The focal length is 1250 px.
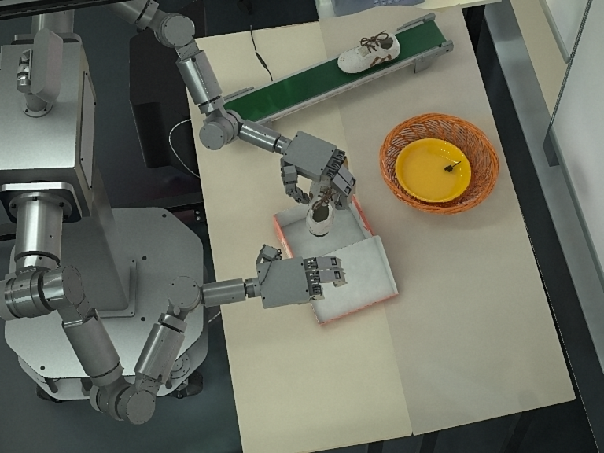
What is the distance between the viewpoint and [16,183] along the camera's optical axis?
2650 millimetres

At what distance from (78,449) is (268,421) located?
3.105 ft

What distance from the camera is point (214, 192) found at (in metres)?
3.29

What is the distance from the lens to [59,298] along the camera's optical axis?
2.51m

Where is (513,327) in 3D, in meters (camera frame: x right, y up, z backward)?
(0.526, -0.251, -3.112)

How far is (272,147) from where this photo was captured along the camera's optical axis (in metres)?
2.96

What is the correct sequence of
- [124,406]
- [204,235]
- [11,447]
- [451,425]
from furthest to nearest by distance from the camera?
[204,235] > [11,447] > [451,425] > [124,406]

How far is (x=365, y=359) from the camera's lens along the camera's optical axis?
10.096 feet

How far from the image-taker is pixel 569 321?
375.7 centimetres

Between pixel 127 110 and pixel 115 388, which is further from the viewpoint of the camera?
pixel 127 110

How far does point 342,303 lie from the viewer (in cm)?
312.5

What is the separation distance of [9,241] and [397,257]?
1457 millimetres

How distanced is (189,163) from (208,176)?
2.484 ft

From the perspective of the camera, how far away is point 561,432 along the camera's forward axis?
3.74 metres

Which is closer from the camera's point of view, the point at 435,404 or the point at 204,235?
the point at 435,404

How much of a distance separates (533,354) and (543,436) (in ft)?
2.42

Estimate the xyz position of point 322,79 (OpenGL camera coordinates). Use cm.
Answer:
(5.4, 39.6, -336.9)

